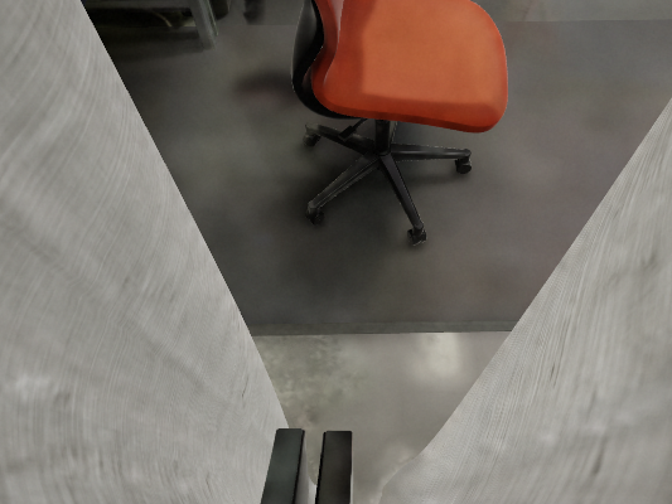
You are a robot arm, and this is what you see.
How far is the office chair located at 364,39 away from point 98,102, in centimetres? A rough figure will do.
That's roughly 137 cm.
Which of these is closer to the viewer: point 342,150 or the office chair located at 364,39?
That would be the office chair located at 364,39.
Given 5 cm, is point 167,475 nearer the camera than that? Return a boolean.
false
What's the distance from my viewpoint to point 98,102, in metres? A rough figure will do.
I'd say 0.08 m.
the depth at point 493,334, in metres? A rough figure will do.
It's 1.47 m away.
